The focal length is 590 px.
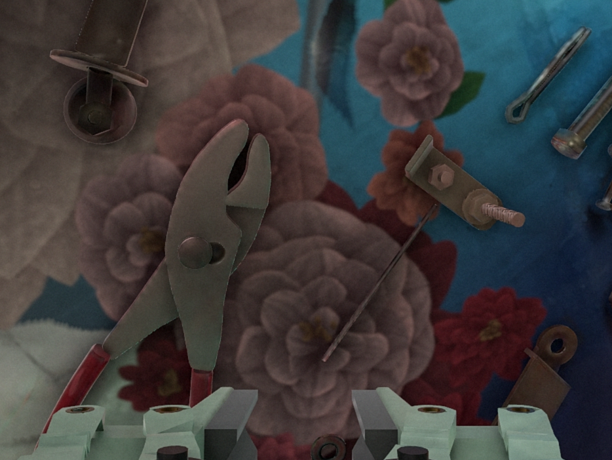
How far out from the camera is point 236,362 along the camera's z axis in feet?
0.756

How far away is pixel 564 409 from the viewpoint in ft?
0.852

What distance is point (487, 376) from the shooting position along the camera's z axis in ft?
0.820

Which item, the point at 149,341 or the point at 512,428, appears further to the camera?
the point at 149,341

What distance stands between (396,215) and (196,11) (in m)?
0.104

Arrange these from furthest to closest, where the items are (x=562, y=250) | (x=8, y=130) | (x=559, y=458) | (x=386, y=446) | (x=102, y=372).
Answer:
1. (x=562, y=250)
2. (x=102, y=372)
3. (x=8, y=130)
4. (x=386, y=446)
5. (x=559, y=458)

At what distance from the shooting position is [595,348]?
25.6 centimetres

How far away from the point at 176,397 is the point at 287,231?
3.07 inches

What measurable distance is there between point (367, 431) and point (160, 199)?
118 mm

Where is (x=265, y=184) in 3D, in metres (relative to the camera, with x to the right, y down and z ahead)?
(-0.014, -0.016, 0.209)

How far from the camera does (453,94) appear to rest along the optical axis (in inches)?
8.72

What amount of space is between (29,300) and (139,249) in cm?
4.3

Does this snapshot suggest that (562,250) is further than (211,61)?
Yes

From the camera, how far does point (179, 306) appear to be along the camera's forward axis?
21.2 centimetres

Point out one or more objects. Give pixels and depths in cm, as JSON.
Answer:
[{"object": "split pin", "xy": [543, 83], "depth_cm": 22.3}, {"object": "red handled pliers", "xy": [222, 230], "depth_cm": 20.9}, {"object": "large metal bolt", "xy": [570, 144], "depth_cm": 22.0}, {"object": "thin metal rod", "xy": [343, 331], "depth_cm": 23.2}, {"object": "flat rusty strap", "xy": [551, 390], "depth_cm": 24.4}]

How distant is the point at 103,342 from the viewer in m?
0.215

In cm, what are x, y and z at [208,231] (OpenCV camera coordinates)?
(-3.4, 0.1, 20.9)

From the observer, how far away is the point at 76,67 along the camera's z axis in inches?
7.44
